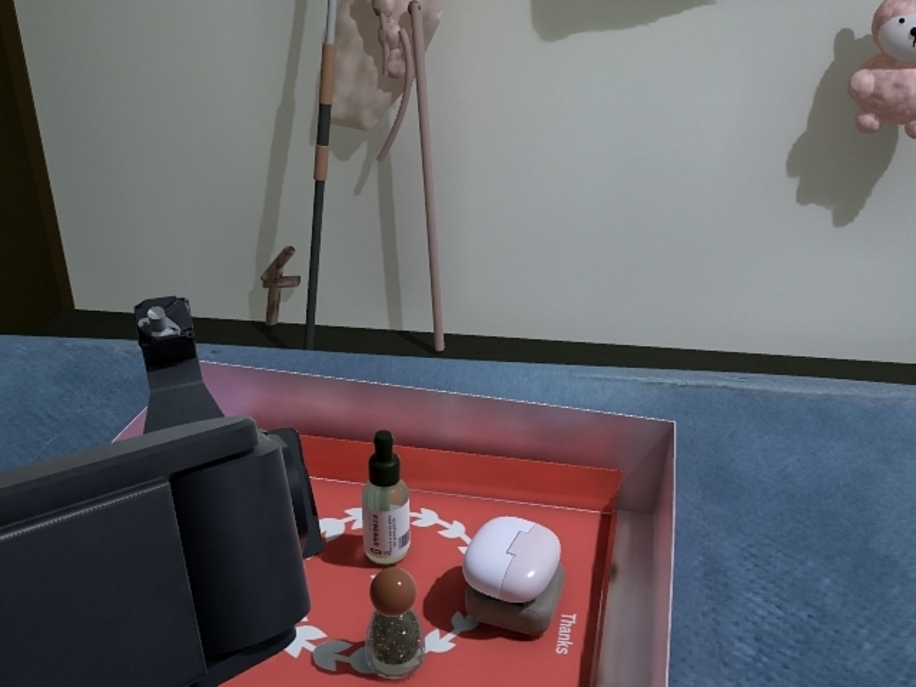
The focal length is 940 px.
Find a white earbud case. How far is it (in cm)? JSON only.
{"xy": [525, 561], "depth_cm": 49.0}
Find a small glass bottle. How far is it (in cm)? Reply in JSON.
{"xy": [381, 504], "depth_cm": 52.5}
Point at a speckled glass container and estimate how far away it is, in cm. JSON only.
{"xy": [401, 657], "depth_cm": 46.8}
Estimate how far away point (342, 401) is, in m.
0.61
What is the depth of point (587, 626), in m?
0.51
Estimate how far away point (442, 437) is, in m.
0.60
